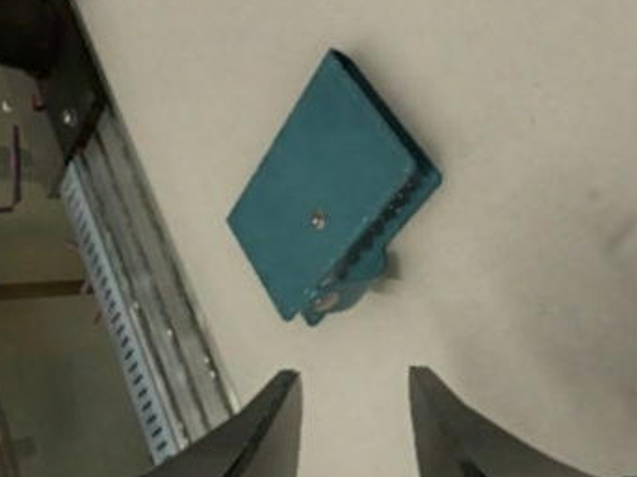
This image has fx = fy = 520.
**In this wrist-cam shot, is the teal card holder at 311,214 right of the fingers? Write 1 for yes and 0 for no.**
0

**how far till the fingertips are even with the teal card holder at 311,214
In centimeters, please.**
Close to 10.7 centimeters.

